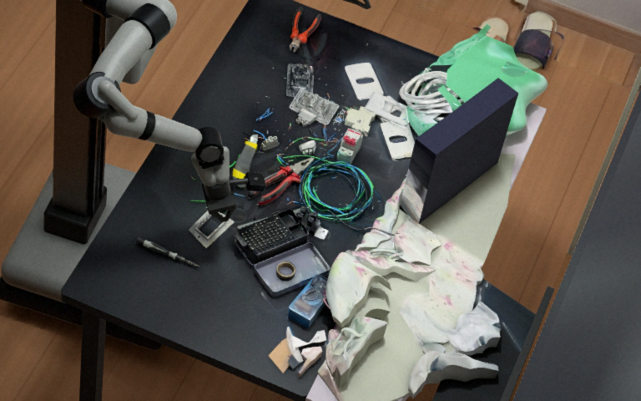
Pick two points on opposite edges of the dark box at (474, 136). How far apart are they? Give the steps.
True size ≈ 34.6 cm
Endpoints: (402, 193), (514, 105)
Size in the image = √((514 - 402)² + (193 - 105)²) = 142 px
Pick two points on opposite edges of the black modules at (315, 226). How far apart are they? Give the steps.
True size ≈ 9.4 cm
Endpoints: (301, 207), (324, 238)
Size in the image = √((324 - 301)² + (238 - 207)²) = 39 px
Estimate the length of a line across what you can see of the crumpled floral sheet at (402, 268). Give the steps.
True size ≈ 32.8 cm
Endpoints: (347, 249), (475, 294)
Size in the image = √((475 - 347)² + (294 - 249)²) = 136 px
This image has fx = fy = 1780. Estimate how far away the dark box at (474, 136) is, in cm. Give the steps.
Distance = focal length × true size / size in the image = 1780 × 34.6 / 142 = 433.7 cm
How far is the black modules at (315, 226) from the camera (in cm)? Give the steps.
Distance = focal length × true size / size in the image = 1780 × 9.4 / 39 = 429.0 cm
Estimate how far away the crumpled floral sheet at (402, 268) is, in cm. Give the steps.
Distance = focal length × true size / size in the image = 1780 × 32.8 / 136 = 429.3 cm
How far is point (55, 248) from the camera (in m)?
4.883
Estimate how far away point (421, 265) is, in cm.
423.5
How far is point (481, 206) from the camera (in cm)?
438.3
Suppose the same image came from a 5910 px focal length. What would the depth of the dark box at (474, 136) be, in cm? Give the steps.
Distance = focal length × true size / size in the image = 5910 × 34.6 / 142 = 1440.0 cm
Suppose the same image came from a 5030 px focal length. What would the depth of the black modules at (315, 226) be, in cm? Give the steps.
Distance = focal length × true size / size in the image = 5030 × 9.4 / 39 = 1212.4 cm
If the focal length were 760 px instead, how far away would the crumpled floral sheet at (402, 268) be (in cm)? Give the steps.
Distance = focal length × true size / size in the image = 760 × 32.8 / 136 = 183.3 cm
